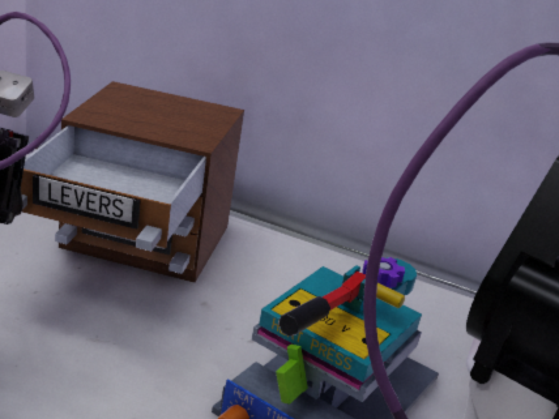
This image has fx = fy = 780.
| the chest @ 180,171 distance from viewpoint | 107.4 centimeters |
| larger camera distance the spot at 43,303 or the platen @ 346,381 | The spot at 43,303 |
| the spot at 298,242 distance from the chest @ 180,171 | 28.5 centimeters |
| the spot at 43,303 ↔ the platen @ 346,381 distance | 44.0 centimeters |
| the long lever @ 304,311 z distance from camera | 76.7 centimeters |
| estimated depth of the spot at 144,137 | 104.1 centimeters |
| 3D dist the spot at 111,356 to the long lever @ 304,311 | 30.8 centimeters |
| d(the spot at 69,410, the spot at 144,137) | 37.4 centimeters |
